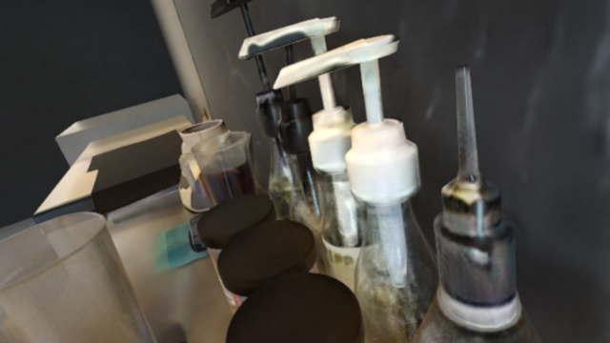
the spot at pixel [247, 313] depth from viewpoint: 24.1 centimeters.
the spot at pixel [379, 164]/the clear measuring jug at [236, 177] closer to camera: The spot at pixel [379, 164].
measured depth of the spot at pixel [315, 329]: 21.5 centimeters.
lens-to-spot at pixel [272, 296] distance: 25.1 centimeters.
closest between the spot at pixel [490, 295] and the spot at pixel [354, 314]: The spot at pixel [490, 295].
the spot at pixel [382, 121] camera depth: 20.2 centimeters.
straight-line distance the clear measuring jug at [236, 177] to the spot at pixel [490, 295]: 57.5 centimeters.
